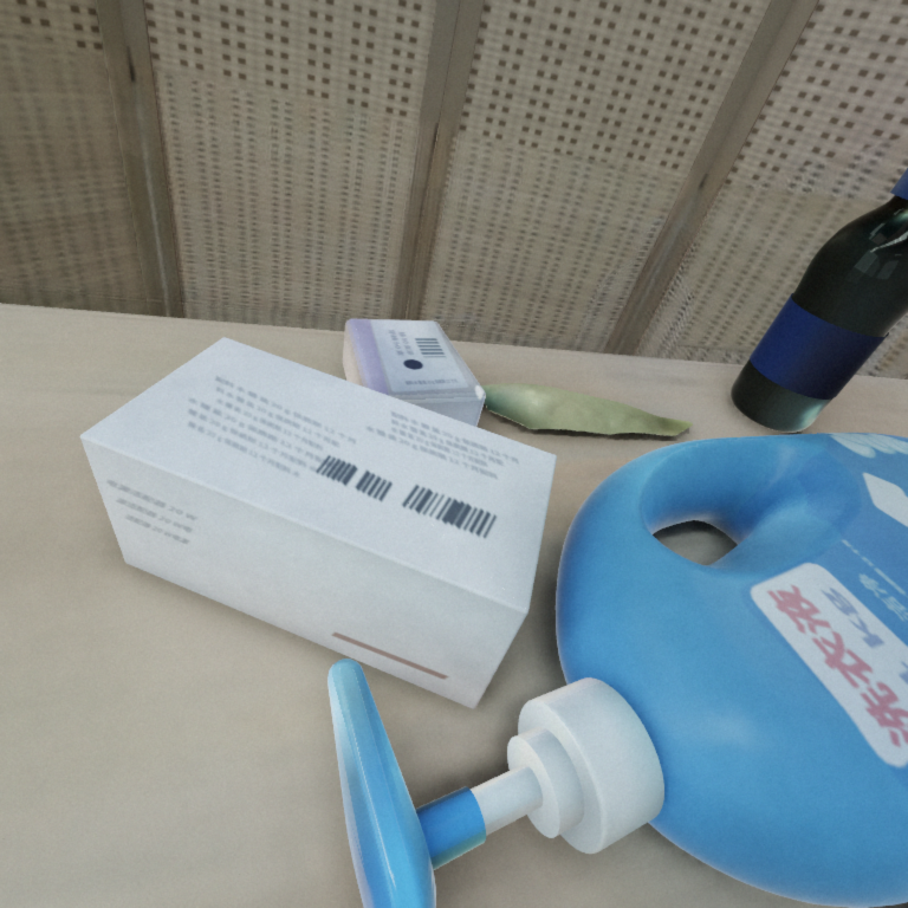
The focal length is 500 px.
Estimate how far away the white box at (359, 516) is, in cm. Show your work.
Real size ≈ 12.4 cm
Opposite edges: (112, 413), (532, 589)
Size in pixels = √((532 − 112)² + (589 − 413)²) = 455 px
Depth = focal length × real size / size in pixels = 500 × 12.4 / 455 = 13.6 cm
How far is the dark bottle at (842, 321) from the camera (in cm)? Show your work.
Real size ≈ 5.5 cm
Opposite edges: (799, 285), (875, 349)
Size in pixels = √((875 − 799)² + (349 − 285)²) = 99 px
Depth = focal length × real size / size in pixels = 500 × 5.5 / 99 = 27.8 cm
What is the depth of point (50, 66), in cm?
69.2
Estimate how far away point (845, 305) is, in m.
0.273
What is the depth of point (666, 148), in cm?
85.6
